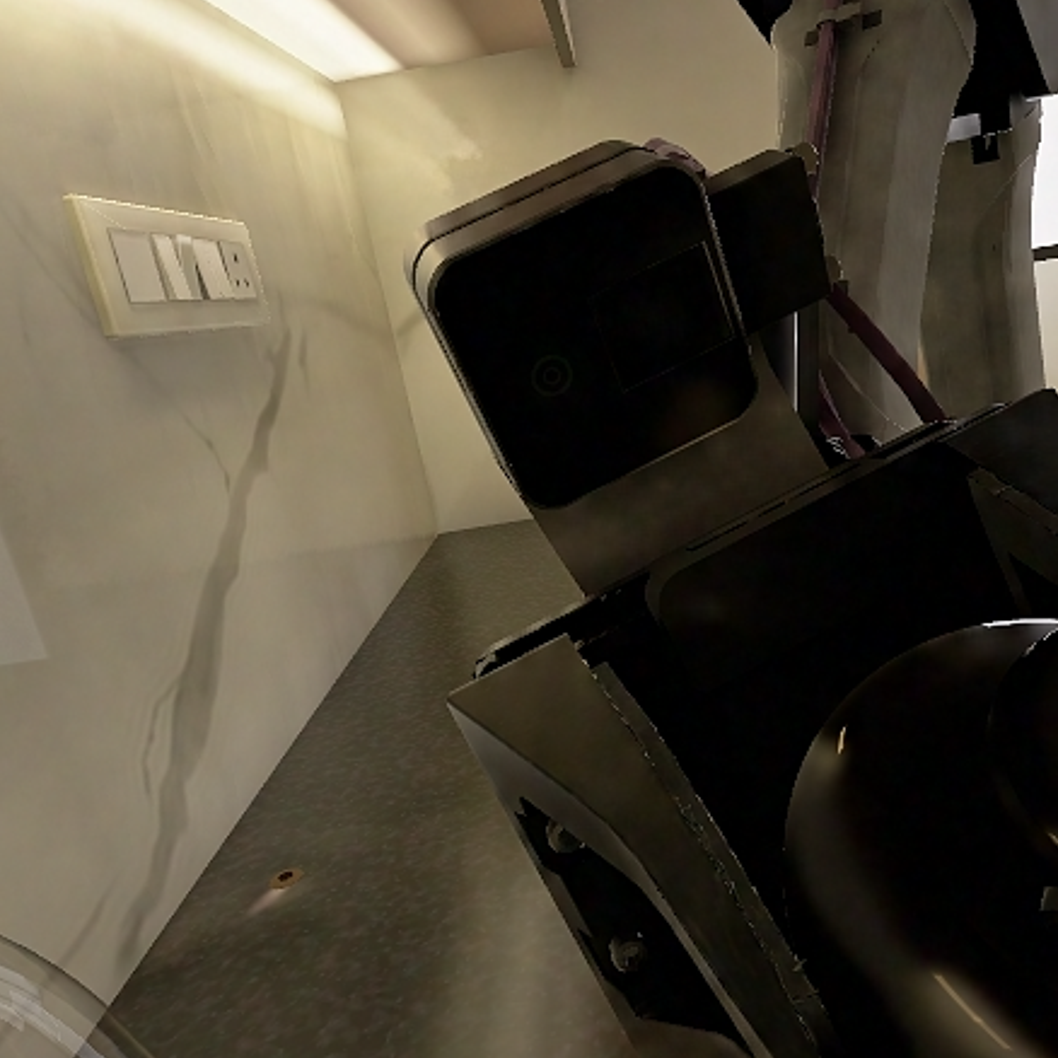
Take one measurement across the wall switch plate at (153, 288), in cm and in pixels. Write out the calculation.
Physical size ≈ 9.2 cm
Opposite edges: (161, 210), (174, 333)
Apparent size = √((174 − 161)² + (333 − 210)²) = 124 px
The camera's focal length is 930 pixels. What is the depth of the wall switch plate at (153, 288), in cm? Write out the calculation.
Distance = focal length × physical size ÷ apparent size = 930 × 9.2 ÷ 124 = 69.0 cm
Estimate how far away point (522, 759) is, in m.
0.120
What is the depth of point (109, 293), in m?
0.582
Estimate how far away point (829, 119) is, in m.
0.313
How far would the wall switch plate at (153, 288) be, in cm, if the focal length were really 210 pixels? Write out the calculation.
Distance = focal length × physical size ÷ apparent size = 210 × 9.2 ÷ 124 = 15.6 cm
